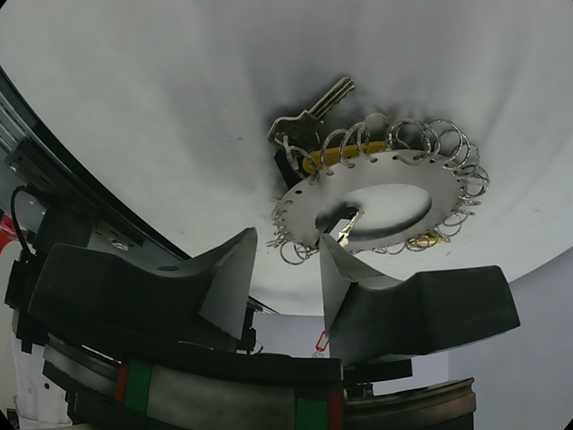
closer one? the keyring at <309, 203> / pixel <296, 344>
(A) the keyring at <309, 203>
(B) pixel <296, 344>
(A) the keyring at <309, 203>
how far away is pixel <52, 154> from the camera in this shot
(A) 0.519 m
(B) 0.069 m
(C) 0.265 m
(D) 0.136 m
(D) 0.136 m
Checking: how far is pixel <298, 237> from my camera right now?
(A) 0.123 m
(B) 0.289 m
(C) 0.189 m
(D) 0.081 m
(C) 0.189 m
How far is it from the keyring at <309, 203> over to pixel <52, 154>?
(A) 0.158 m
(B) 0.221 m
(B) 0.221 m
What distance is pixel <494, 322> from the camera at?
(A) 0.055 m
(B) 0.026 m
(B) 0.026 m
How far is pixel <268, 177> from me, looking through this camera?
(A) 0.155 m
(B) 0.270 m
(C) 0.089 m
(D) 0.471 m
(A) 0.155 m
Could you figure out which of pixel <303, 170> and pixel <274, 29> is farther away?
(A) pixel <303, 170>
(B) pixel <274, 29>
(A) pixel <303, 170>
